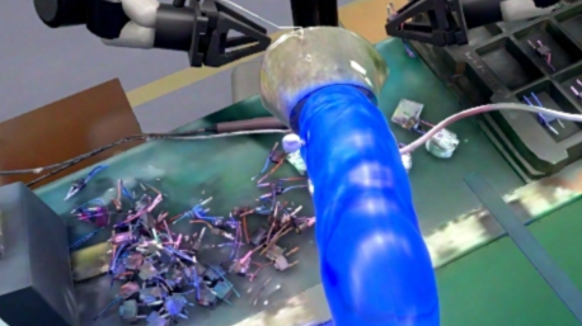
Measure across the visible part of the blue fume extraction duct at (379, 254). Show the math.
Real size: about 9.8 cm
Edges: (320, 267), (425, 244)
Size in the image = sqrt((425 - 320)^2 + (267 - 244)^2) = 107 px
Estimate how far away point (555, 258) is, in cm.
88.0
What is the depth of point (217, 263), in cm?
90.9
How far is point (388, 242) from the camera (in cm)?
61.0
